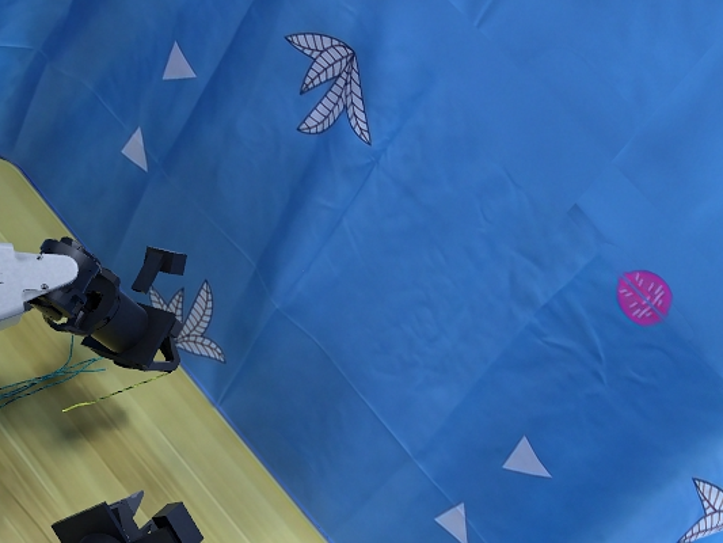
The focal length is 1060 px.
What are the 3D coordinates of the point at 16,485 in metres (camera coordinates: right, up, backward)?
(-0.396, -0.245, -1.215)

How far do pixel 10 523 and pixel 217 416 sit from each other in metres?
0.314

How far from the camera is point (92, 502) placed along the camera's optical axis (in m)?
1.245

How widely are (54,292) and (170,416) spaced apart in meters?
0.377

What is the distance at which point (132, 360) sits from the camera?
1141mm

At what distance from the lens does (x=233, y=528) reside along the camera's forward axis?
51.52 inches

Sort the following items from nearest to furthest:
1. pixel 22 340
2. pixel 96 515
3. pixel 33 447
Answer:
pixel 96 515 → pixel 33 447 → pixel 22 340

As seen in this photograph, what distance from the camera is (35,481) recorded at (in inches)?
48.40

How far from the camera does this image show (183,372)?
1426 mm

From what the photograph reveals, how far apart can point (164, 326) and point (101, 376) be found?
259 millimetres

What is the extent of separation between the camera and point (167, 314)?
115.3 centimetres

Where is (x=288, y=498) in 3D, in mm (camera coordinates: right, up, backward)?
(-95, -295, -1373)

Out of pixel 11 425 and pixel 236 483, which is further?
pixel 236 483

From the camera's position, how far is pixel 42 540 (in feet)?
3.896

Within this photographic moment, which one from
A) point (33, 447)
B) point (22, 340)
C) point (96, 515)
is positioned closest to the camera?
point (96, 515)

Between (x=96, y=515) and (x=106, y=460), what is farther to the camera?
(x=106, y=460)

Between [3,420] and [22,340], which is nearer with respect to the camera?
[3,420]

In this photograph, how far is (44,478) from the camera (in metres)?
1.236

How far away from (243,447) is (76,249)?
43.2cm

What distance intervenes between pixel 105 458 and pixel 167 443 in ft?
0.282

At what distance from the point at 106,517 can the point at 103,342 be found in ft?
0.692

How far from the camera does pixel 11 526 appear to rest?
1.182m

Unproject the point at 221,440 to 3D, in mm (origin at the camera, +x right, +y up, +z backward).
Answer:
(-183, -221, -1384)
